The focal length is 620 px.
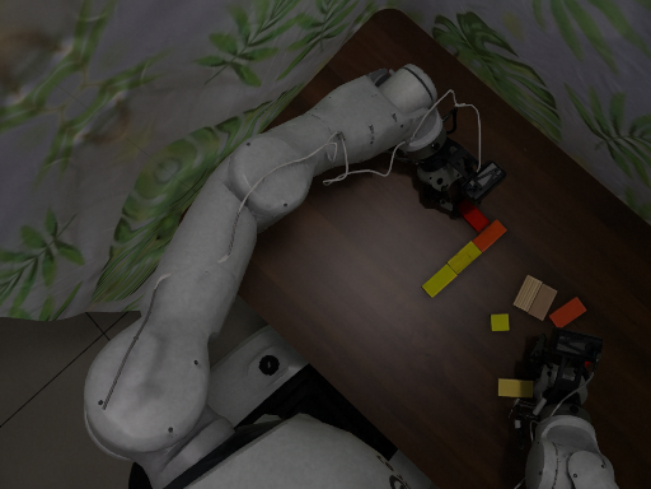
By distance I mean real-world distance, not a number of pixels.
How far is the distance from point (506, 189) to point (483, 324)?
0.816 ft

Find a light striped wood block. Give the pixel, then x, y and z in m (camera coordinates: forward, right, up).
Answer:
(523,293), at (1.106, 0.350, -0.087)

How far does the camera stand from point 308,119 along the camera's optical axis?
0.82 meters

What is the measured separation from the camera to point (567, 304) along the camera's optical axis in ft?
3.61

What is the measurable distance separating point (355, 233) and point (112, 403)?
652mm

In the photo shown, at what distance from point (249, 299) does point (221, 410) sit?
48.6 cm

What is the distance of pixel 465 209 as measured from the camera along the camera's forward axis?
3.670 ft

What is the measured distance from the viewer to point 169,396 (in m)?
0.58

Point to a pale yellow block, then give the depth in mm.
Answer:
[513,387], 1090 mm

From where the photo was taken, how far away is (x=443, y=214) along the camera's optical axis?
3.748 feet

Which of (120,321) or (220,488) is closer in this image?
(220,488)

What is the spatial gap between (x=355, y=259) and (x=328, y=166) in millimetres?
335

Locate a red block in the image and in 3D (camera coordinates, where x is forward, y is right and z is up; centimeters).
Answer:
(472, 217), at (111.6, 26.2, 4.9)

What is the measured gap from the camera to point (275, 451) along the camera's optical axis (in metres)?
0.58

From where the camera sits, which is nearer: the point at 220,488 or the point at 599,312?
the point at 220,488

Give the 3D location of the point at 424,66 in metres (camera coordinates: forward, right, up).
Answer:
(1.173, 0.185, 0.333)

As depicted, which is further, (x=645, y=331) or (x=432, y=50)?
(x=432, y=50)

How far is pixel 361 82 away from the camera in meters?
0.90

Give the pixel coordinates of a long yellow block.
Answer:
(467, 251)

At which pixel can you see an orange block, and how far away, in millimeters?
[493,234], 1119 millimeters

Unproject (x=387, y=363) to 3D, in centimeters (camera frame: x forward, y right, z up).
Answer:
(112.0, 11.0, -21.3)

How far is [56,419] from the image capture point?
1.88 metres
